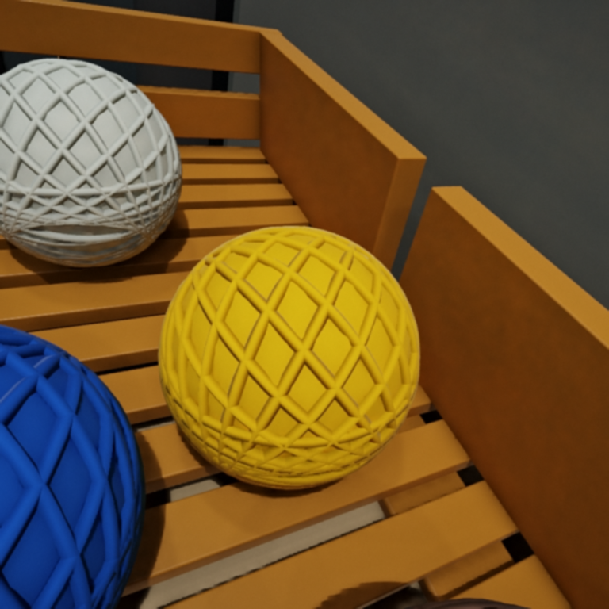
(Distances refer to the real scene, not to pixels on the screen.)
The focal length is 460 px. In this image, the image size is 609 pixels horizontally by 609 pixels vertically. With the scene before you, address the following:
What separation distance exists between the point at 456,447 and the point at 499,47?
0.710ft

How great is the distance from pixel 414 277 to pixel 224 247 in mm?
97

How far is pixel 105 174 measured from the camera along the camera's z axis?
185 millimetres

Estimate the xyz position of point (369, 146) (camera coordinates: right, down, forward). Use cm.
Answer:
(3.1, -7.5, 21.7)

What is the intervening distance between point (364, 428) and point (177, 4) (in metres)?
0.954

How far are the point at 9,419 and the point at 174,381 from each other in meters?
0.053

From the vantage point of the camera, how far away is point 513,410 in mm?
167

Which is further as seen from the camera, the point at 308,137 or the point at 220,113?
the point at 220,113

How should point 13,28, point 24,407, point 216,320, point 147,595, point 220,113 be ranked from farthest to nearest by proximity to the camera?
point 220,113, point 13,28, point 147,595, point 216,320, point 24,407

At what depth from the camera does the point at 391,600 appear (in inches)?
6.54

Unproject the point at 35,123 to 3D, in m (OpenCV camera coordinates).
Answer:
(-0.102, -0.069, 0.173)

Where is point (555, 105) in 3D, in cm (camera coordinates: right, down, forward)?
(12.5, -9.9, 22.7)

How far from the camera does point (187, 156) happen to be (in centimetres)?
34.4

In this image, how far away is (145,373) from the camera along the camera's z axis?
19.4cm

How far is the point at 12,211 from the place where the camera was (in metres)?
0.184

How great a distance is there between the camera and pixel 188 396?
0.429ft

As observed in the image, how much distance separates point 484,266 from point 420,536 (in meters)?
0.101

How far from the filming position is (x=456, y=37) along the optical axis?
0.280 m

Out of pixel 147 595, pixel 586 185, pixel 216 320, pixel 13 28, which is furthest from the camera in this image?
pixel 13 28

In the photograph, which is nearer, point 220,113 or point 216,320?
point 216,320

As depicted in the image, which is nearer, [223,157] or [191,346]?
[191,346]

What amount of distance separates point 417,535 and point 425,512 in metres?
0.010

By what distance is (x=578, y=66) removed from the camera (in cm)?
21.5
